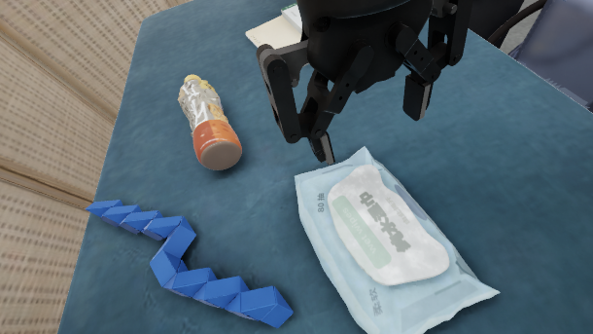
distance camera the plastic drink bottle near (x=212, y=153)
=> 12.4 inches.
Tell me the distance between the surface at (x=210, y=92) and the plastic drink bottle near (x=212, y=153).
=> 5.1 inches.
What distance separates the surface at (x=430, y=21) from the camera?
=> 6.3 inches.
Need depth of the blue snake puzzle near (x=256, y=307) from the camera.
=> 8.4 inches.
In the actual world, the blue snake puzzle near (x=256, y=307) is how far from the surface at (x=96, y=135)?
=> 41.9 inches.
